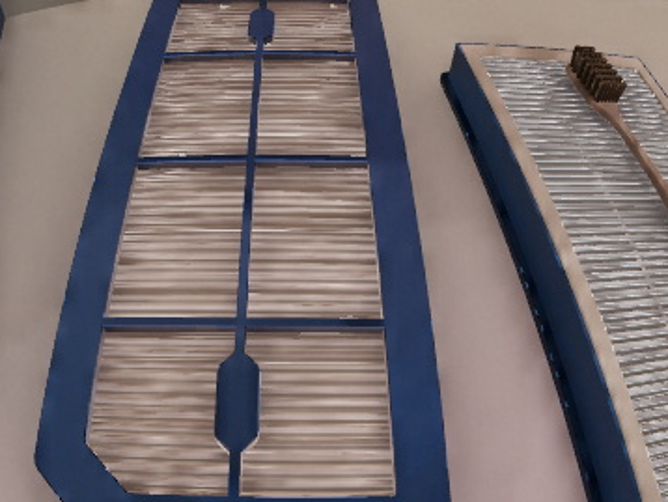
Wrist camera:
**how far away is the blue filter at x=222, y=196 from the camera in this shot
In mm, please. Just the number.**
160

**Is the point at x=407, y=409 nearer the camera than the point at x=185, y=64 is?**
Yes.

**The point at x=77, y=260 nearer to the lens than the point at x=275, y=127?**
Yes.

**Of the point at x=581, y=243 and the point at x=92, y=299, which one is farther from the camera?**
point at x=581, y=243

